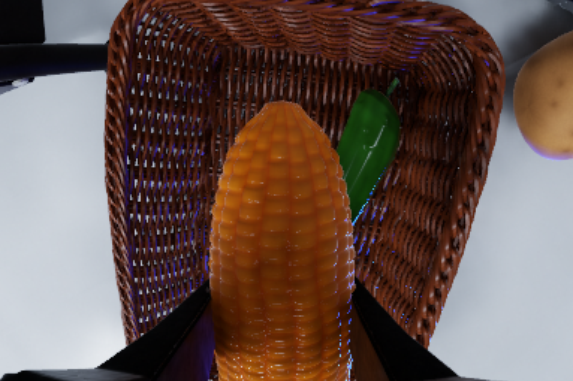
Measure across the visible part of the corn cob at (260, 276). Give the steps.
True size: about 4.5 cm
Opposite edges: (209, 279), (354, 273)
Apparent size = sqrt((354 - 209)^2 + (279 - 273)^2) = 145 px
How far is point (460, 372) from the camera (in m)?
0.28
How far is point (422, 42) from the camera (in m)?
0.16
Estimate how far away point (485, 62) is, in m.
0.15
